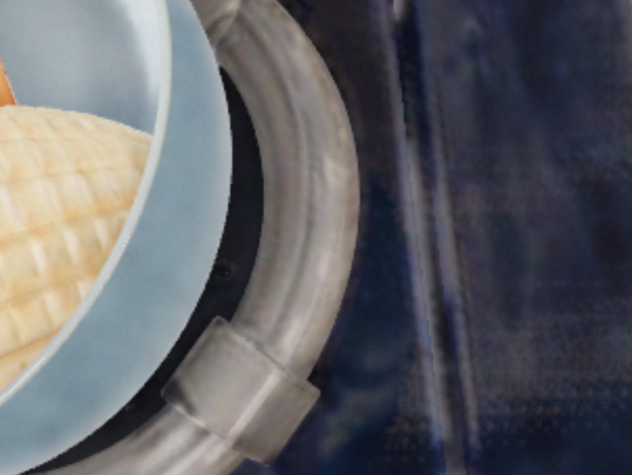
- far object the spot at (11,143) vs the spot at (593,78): the spot at (593,78)
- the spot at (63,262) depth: 14.6 cm
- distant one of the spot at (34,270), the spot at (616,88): the spot at (616,88)
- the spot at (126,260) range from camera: 14.4 cm
